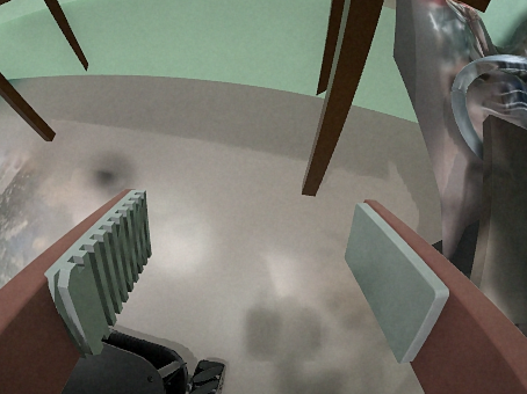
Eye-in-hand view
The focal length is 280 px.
How much more must the gripper move forward for its fingers to be level with the spot at x=497, y=303 (centimeters)? Return JSON.
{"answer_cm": 13.4}
side-to-side offset of the spot at x=488, y=264 from fingertips
(Unit: centimeters) Return JSON. Count right as positive.
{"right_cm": 35.5}
How far should I advance the hand so its fingertips are level with the spot at x=493, y=292 (centimeters)? Return JSON.
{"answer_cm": 14.6}
How far ahead of the fingertips, along the gripper's axis, is the spot at x=488, y=264 (centimeters)? Return JSON.
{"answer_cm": 17.5}
Q: lateral offset of the spot at x=497, y=303 from the end effector's fingertips. (Unit: centimeters) Return JSON. Use signs: + is right.
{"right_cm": 36.7}
how far to strafe and how far to raise or lower to aim at the spot at x=493, y=292
(Unit: centimeters) Return JSON. Count right and up as positive.
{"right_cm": 36.1, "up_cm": -18.3}
